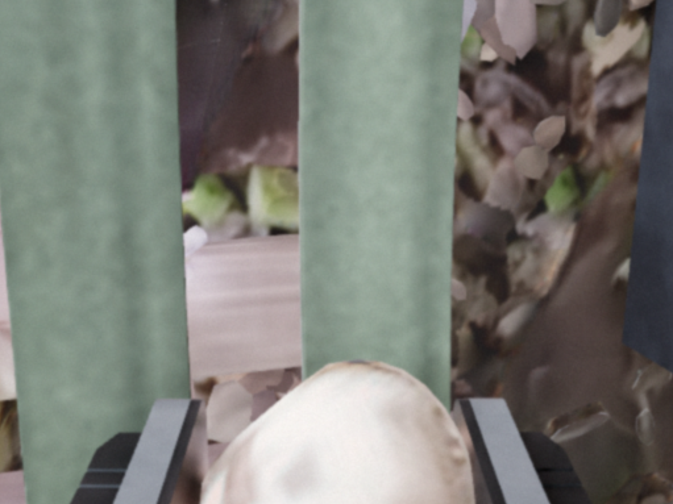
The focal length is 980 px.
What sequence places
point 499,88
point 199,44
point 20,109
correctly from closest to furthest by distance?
point 20,109 → point 199,44 → point 499,88

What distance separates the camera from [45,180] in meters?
0.150

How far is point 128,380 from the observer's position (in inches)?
6.34

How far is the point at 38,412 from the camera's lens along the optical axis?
15.7cm

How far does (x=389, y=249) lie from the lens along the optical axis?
171 mm

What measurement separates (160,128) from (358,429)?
6.1 cm

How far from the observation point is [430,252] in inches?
6.83

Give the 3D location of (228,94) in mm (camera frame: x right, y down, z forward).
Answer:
(-34, -49, 305)

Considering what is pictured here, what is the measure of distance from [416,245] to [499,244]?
18.8cm

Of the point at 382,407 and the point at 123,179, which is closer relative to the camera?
the point at 382,407

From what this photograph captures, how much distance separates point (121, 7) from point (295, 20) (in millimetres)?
166

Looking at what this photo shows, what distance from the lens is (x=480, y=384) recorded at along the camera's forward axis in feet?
1.203

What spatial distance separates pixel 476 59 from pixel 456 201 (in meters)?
0.049

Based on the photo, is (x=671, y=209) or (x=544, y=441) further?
(x=671, y=209)

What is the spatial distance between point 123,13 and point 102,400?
0.204 ft

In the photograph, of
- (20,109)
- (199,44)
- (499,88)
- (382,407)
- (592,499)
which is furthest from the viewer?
(592,499)

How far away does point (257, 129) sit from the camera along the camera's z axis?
12.28 inches

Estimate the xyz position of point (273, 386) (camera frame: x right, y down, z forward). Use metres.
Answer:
(-0.022, 0.046, 0.334)

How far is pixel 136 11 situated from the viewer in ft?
0.482

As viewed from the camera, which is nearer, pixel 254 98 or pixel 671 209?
pixel 254 98

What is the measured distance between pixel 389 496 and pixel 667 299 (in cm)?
25.4

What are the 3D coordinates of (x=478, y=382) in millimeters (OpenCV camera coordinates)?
(53, 49, 366)

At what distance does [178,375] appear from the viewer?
164mm
